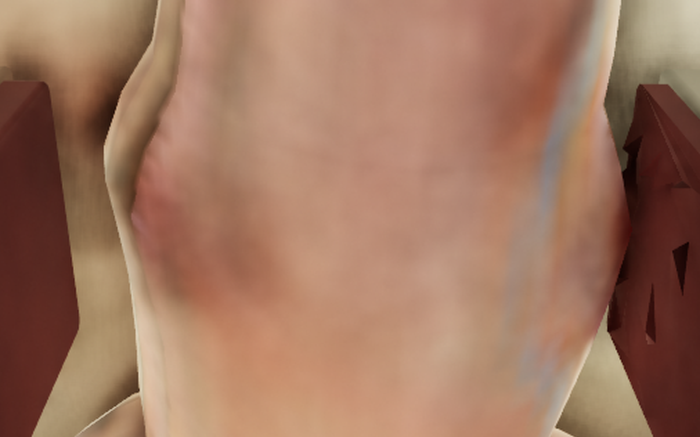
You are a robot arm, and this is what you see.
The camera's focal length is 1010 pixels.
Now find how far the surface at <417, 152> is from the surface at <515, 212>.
0.8 centimeters
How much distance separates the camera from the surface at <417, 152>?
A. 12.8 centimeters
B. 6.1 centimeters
B. 6.1 centimeters
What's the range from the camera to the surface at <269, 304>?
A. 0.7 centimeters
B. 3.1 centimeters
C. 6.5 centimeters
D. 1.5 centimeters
C. 6.5 centimeters
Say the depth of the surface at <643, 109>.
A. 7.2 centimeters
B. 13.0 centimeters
A. 7.2 centimeters
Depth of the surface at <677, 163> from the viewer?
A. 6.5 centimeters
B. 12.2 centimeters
A. 6.5 centimeters
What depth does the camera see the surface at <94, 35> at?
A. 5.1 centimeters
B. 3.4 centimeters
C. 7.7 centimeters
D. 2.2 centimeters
C. 7.7 centimeters
